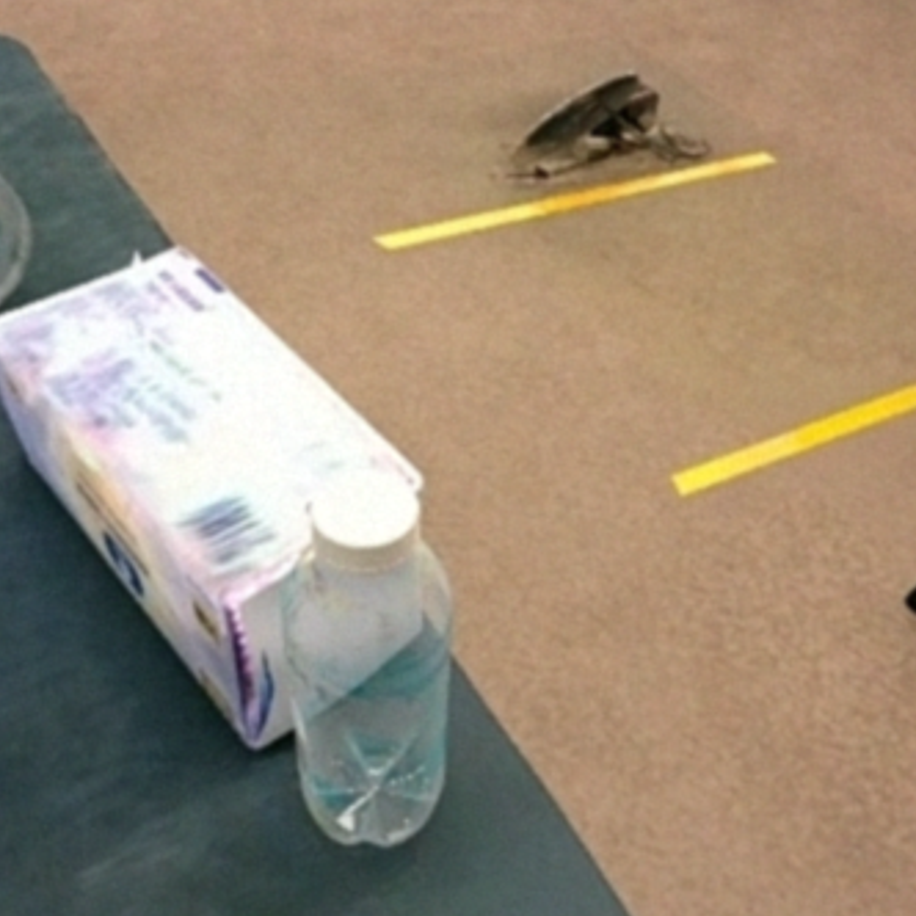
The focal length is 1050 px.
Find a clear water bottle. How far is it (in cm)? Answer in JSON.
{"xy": [371, 721], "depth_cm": 32.1}
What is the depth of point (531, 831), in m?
0.40
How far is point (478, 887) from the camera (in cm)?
38.4
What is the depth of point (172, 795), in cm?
39.8
